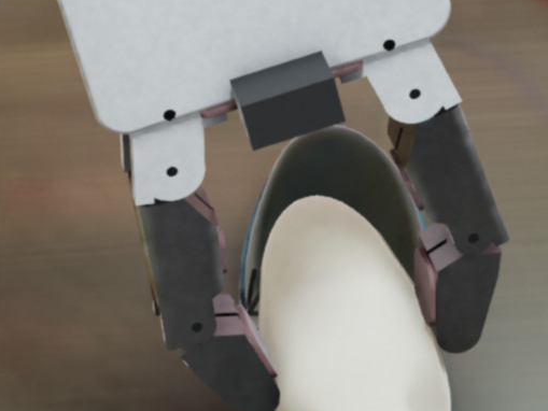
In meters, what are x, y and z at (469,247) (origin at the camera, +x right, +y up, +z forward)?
(0.086, -0.019, 1.335)

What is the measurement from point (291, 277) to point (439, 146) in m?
0.106

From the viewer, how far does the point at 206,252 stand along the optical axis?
1.307m

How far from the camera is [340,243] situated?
1.372m

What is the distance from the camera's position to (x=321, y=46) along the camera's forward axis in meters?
1.265

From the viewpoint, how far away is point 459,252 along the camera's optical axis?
1341 mm

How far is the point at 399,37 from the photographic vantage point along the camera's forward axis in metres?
1.270

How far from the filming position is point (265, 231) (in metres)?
1.529

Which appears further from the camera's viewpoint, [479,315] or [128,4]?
[479,315]

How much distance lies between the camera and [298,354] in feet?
4.421

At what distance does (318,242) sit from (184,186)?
0.105 metres

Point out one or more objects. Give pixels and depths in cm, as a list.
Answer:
- beige shoe tree (340, 407): 132.6 cm

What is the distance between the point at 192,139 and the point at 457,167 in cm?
11.9

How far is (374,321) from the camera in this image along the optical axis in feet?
4.418

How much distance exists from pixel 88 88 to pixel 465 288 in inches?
8.06

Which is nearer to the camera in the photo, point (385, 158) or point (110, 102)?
point (110, 102)

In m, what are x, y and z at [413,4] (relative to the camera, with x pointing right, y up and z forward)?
(0.058, 0.083, 1.263)

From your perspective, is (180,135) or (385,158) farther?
(385,158)
